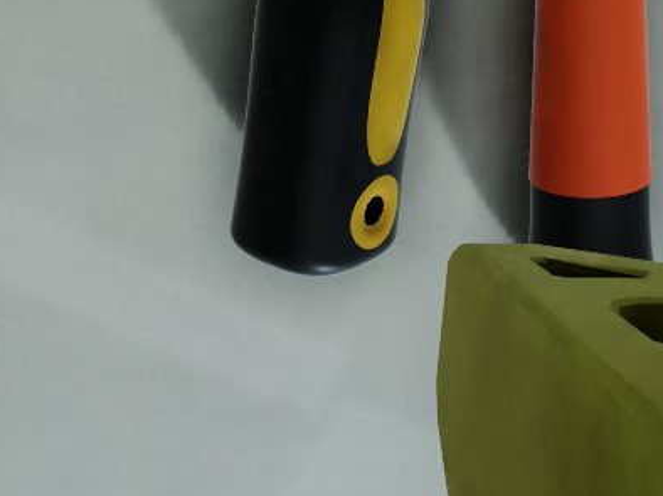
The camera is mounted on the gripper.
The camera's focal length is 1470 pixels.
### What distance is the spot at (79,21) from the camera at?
I'd estimate 15.2 centimeters.

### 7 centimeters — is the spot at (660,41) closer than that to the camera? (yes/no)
No

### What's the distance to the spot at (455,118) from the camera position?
The spot at (455,118) sits about 15.9 centimeters away.

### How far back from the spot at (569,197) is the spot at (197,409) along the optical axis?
Roughly 2.3 centimeters farther from the camera.

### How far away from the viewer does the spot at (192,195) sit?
It's about 16.1 centimeters away.

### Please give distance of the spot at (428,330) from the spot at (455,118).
Around 2.5 centimeters.

